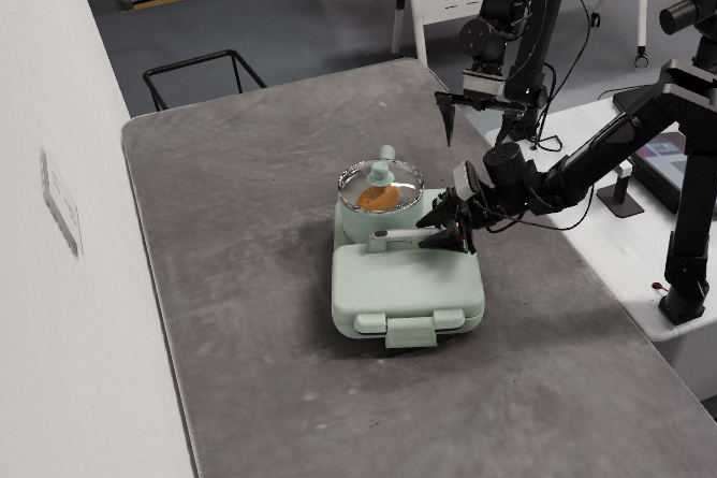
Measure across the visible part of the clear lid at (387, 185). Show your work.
True size ≈ 15.5 cm
Edges: (338, 185), (423, 185)
Size in the image = 423 - 338 = 85 px
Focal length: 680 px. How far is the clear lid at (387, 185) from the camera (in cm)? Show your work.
Depth = focal length × true size / size in the image = 680 × 15.5 / 85 = 124.0 cm
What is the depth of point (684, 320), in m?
1.188
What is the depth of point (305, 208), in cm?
142.9
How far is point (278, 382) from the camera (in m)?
1.132
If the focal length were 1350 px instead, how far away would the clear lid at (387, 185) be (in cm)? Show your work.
Depth = focal length × true size / size in the image = 1350 × 15.5 / 85 = 246.2 cm
